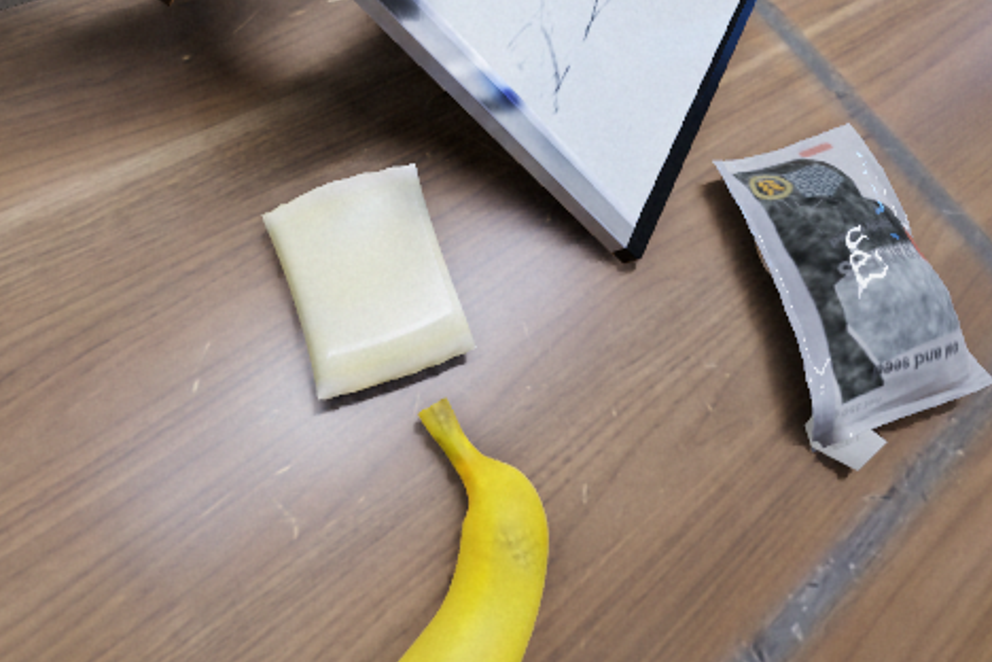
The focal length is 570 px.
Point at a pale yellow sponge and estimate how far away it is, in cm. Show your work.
Location: (384, 325)
Endpoints: (294, 302), (442, 256)
Size in the image = sqrt((442 - 294)**2 + (302 - 256)**2) = 155 px
Real size ~ 7.1 cm
Distance = focal length * real size / size in the image = 570 * 7.1 / 155 = 26.1 cm
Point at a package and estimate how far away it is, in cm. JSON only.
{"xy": [825, 245], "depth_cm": 28.7}
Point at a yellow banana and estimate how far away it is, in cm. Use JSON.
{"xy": [501, 580], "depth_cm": 21.6}
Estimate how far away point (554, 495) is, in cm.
26.4
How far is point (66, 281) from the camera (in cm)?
25.4
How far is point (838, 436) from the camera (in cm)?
28.2
